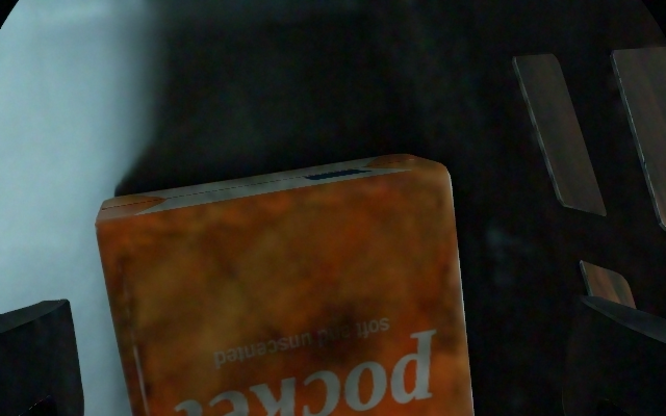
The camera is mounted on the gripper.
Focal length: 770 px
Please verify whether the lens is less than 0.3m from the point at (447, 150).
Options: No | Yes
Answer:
Yes
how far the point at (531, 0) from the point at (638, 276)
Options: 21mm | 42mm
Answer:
42mm
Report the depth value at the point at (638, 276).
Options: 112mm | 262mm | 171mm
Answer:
112mm
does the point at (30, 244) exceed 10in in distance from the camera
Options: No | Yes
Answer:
No
